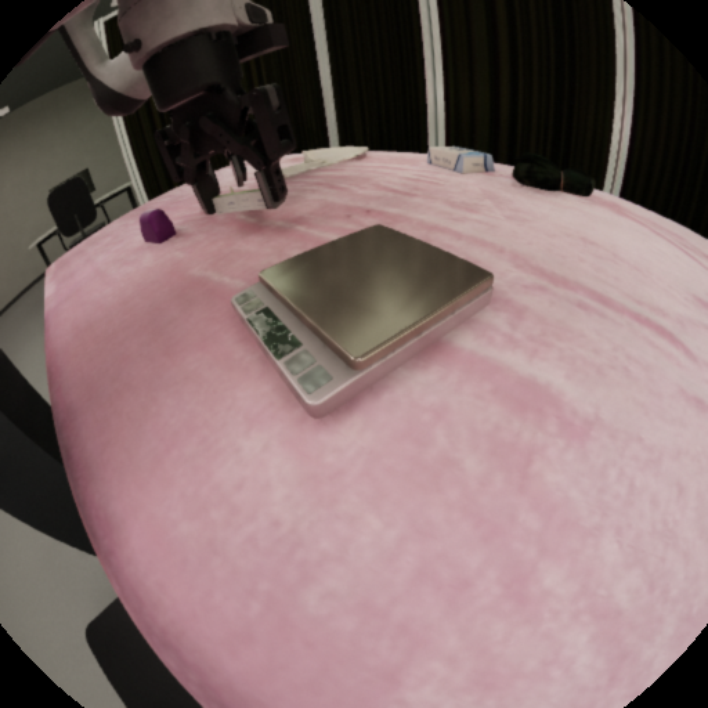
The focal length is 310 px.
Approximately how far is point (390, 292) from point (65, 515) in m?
0.542

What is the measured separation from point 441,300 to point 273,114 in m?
0.176

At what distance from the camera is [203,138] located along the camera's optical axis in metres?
0.188

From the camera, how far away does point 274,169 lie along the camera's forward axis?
0.684 feet

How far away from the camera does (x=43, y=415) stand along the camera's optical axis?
0.281m

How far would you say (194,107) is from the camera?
163 mm

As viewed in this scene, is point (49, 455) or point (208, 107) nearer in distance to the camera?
point (208, 107)

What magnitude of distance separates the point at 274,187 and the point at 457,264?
0.160m

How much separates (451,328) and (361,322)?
0.152 feet

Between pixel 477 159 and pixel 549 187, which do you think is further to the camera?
pixel 477 159

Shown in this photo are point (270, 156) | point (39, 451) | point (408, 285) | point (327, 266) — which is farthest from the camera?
point (39, 451)

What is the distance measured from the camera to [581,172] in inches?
12.12

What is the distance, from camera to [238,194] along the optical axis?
24.5 centimetres

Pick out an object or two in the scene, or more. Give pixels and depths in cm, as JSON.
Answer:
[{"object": "purple block", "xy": [154, 230], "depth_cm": 30.3}, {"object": "kitchen scale", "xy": [346, 322], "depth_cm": 12.9}]

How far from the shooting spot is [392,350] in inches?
4.78

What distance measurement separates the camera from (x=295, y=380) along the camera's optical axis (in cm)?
12.0

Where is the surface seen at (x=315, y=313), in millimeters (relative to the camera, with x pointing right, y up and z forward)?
(-17, 18, 136)

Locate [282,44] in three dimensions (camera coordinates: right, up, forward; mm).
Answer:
(-61, 266, 162)
